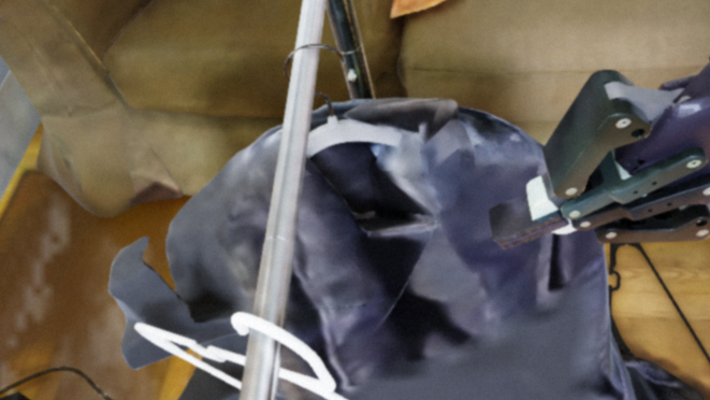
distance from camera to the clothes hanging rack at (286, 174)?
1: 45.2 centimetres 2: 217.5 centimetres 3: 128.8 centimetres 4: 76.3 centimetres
1

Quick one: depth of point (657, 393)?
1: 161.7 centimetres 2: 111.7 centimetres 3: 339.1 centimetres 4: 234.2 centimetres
2

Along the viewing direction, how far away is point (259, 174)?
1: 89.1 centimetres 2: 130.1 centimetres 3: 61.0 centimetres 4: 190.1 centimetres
3

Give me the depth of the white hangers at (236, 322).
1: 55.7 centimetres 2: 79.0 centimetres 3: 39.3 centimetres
3

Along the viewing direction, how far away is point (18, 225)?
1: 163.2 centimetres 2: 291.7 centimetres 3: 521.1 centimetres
1

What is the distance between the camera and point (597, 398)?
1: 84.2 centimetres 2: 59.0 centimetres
1

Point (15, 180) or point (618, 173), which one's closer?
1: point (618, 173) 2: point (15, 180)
1

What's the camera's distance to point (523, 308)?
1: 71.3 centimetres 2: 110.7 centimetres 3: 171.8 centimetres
1

